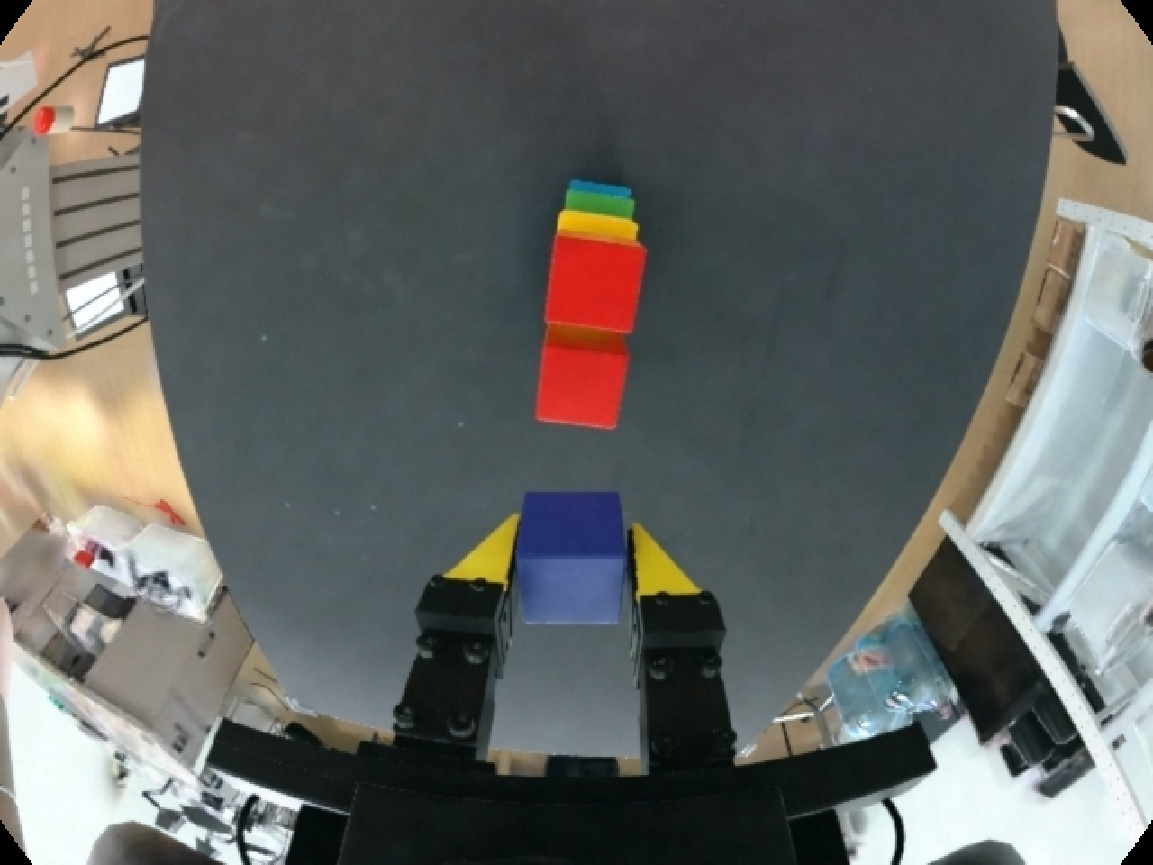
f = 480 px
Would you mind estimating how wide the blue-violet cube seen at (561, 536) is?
Probably around 30 millimetres.
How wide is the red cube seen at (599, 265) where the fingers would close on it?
About 30 millimetres.
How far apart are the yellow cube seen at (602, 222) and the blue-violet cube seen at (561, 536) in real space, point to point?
That's roughly 116 millimetres.
